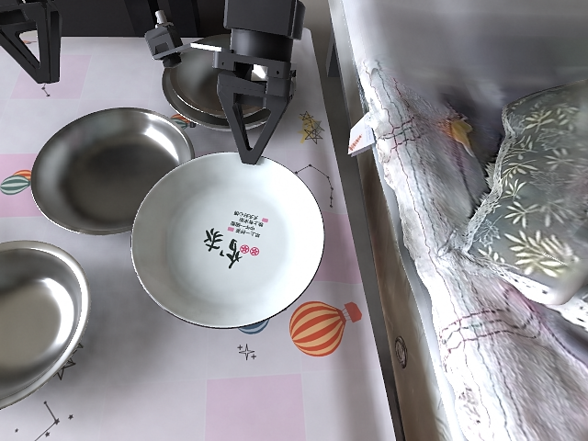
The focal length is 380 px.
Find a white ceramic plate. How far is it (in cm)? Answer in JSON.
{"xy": [231, 216], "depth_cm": 38.8}
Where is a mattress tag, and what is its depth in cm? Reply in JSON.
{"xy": [357, 140], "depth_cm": 53.8}
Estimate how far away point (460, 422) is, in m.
0.354
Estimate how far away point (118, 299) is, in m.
0.415
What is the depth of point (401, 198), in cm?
44.6
